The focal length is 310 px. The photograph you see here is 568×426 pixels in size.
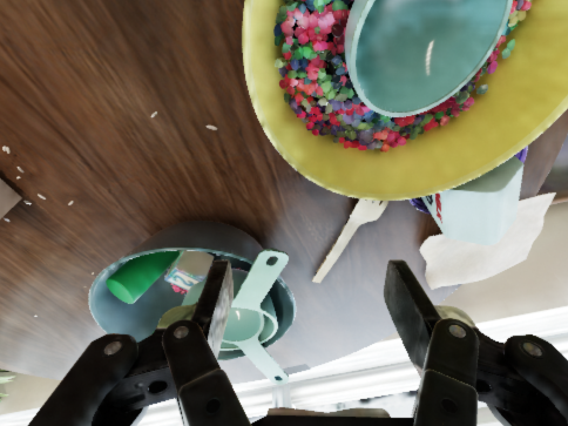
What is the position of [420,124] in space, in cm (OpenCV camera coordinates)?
(9.2, -5.9, 21.0)

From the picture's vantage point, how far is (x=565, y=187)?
2.255 feet

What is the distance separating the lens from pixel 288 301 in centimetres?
28.7

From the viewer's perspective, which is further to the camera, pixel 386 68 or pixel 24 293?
pixel 24 293

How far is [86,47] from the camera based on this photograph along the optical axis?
0.196 m

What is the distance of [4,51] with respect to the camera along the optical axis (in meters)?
0.196

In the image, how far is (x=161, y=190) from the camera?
0.884 ft

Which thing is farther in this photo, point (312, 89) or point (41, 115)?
point (41, 115)

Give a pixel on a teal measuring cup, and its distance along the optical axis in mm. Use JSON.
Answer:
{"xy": [252, 297], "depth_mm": 255}

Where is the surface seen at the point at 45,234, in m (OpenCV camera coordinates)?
(-0.223, 0.020, 0.295)

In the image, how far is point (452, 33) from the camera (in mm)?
173

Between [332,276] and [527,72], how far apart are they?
0.250 metres

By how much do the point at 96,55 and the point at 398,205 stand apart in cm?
26.2

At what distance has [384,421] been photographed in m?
0.075

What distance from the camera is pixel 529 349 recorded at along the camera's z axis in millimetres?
89

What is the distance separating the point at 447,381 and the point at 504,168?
17.9 centimetres

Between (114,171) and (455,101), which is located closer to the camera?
(455,101)

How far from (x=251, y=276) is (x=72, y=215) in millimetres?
177

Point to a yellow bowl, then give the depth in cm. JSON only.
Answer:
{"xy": [451, 157], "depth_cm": 20.3}
